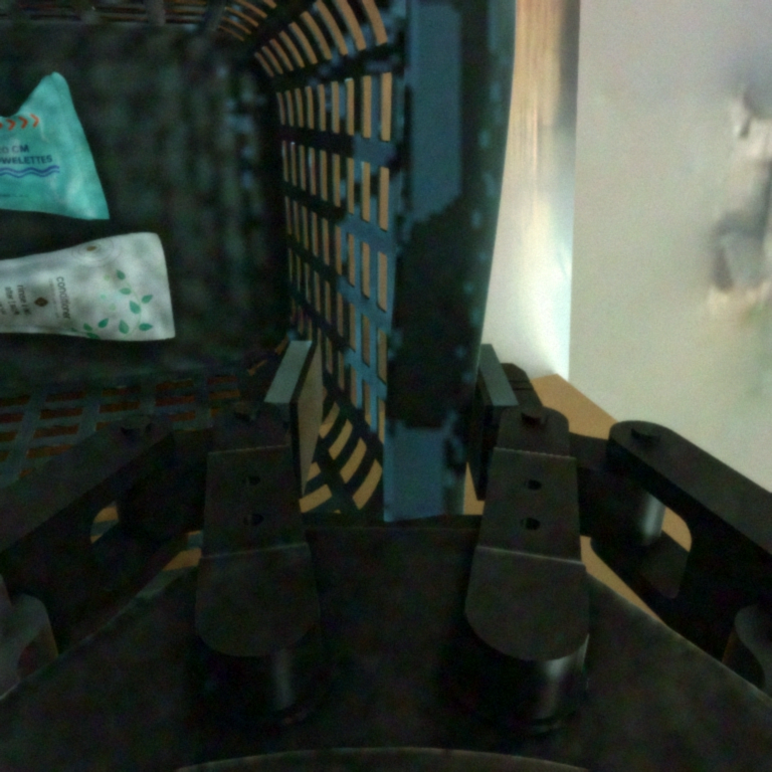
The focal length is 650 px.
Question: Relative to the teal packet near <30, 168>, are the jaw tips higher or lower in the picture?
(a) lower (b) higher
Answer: (a) lower

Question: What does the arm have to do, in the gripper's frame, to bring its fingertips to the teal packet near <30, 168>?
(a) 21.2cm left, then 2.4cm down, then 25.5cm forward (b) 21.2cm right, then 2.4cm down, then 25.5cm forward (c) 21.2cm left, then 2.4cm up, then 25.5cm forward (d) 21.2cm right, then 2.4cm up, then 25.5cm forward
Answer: (c) 21.2cm left, then 2.4cm up, then 25.5cm forward

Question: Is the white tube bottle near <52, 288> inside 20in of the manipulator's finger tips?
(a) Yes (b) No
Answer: (a) Yes

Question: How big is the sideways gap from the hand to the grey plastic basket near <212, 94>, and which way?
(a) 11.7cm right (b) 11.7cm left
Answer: (b) 11.7cm left

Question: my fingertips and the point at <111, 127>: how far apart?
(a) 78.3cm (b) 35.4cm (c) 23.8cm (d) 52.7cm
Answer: (b) 35.4cm

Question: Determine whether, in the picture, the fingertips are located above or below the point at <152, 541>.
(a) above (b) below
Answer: (a) above

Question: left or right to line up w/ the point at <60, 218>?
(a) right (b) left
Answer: (b) left

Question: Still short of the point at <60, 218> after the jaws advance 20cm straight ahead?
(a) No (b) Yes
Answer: (b) Yes

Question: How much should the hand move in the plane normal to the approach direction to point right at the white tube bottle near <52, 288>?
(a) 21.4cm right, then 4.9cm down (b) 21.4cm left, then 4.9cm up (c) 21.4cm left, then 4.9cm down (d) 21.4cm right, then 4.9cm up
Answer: (c) 21.4cm left, then 4.9cm down

